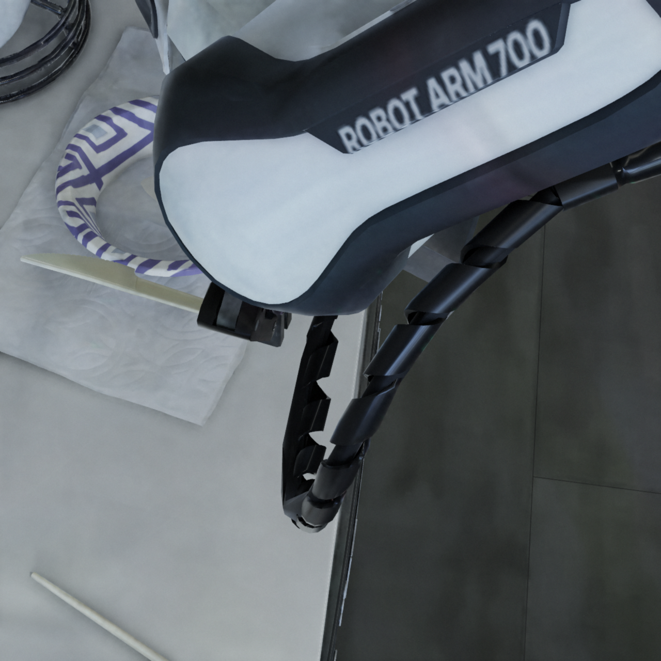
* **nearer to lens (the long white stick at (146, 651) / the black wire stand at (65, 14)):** long white stick
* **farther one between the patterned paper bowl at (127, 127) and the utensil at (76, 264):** patterned paper bowl
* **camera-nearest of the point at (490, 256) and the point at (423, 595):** point at (490, 256)
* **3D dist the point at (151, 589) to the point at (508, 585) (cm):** 102.9
